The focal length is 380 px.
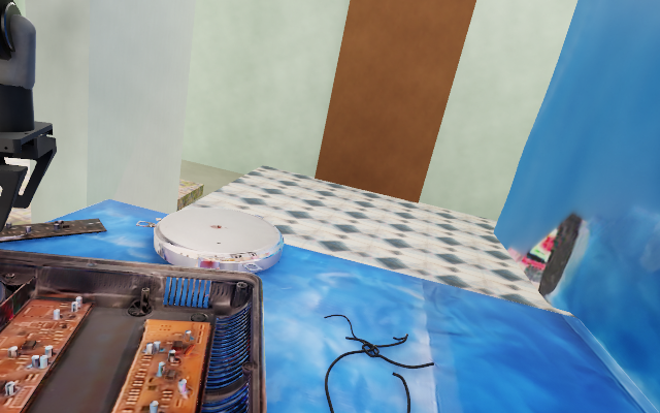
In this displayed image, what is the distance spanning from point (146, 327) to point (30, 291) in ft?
0.427

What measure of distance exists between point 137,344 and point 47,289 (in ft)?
0.406

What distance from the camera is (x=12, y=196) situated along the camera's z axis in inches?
14.84

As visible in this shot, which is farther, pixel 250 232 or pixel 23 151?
pixel 250 232

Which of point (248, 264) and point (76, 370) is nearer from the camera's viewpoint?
point (76, 370)

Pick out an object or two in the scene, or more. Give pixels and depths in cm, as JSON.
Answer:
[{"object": "long dark circuit board", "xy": [34, 228], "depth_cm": 53.2}, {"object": "yellow-orange circuit board", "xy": [159, 373], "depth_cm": 32.9}, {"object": "round flat disc", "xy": [180, 234], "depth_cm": 54.7}]

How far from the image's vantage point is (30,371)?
30.8cm

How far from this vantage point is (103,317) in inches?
15.30

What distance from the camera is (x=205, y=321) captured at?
415 mm

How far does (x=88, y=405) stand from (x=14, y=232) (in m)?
0.341

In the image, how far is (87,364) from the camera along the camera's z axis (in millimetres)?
329

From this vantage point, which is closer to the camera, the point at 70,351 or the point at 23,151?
the point at 70,351

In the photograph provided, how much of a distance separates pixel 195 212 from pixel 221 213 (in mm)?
42

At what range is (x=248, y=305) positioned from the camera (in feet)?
1.405

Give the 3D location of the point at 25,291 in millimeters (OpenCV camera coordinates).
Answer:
(-303, 84, 382)

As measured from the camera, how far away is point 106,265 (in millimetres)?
416

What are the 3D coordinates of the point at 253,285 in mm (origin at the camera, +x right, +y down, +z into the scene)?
(-88, 90, 440)

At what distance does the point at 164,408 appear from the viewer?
11.81 inches
